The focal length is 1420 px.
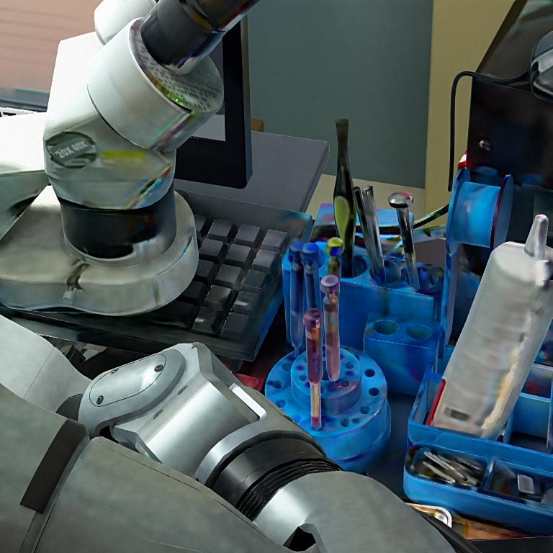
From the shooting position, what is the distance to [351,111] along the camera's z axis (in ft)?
6.898

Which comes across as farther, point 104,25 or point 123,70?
point 104,25

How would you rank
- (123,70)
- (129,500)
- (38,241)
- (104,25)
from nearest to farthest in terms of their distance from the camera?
(129,500) < (123,70) < (104,25) < (38,241)

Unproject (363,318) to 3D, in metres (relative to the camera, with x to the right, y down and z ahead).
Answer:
(0.055, 0.027, 0.908)

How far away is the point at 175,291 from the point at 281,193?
0.176 meters

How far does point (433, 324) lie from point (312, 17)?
1.185 metres

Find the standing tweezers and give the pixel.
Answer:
(372,220)

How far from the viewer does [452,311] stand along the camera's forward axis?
89.9 centimetres

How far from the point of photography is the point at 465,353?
31.81 inches

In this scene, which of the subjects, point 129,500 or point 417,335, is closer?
point 129,500

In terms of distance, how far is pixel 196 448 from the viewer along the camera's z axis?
555 mm

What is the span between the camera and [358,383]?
0.848 meters

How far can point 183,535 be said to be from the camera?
0.425 meters

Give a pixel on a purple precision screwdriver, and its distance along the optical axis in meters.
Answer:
[331,299], 0.799 meters

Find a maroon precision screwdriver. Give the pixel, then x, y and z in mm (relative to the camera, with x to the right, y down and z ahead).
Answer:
[313,331], at (21, 31, 793)

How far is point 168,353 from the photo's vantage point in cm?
61.9

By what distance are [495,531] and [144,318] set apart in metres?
0.256

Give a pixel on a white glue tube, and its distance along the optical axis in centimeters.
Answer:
[483, 357], 80.1 centimeters

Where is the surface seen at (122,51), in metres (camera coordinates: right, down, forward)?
(-0.079, -0.116, 0.732)

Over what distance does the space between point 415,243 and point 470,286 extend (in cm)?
11.4

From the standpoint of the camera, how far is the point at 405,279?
2.915 feet
